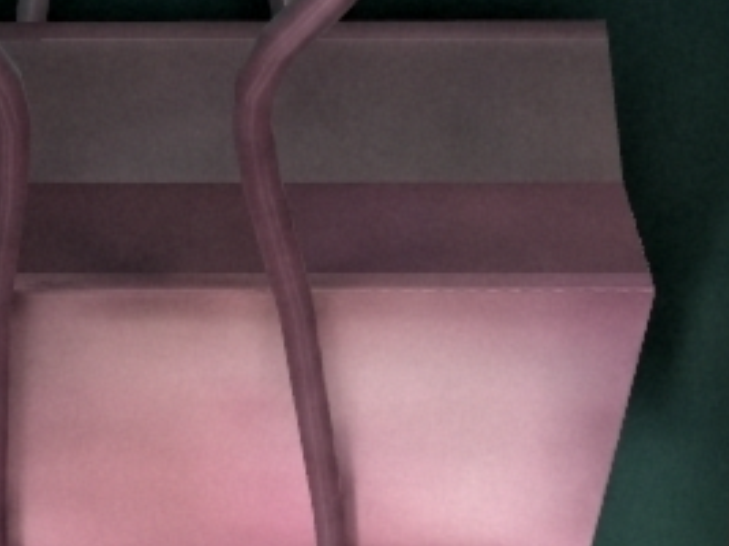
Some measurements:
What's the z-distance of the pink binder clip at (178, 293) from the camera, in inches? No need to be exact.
4
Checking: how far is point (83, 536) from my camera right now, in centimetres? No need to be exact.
13
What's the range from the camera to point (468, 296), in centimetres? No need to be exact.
11
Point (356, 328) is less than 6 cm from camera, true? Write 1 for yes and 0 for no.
0
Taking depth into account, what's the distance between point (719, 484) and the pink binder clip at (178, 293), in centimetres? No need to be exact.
6
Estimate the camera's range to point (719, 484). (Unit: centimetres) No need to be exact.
15
